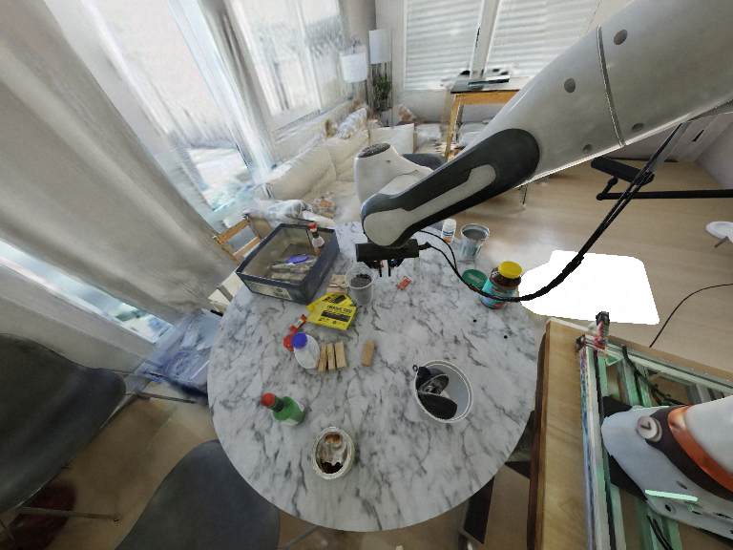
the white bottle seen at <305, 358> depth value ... 568 mm
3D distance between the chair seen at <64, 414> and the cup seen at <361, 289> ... 1401 mm
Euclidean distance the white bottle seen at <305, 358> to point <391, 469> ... 313 mm
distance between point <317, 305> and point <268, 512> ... 637 mm
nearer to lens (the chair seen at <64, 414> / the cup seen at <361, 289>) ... the cup
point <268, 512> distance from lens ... 657 mm
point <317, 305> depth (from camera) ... 786 mm
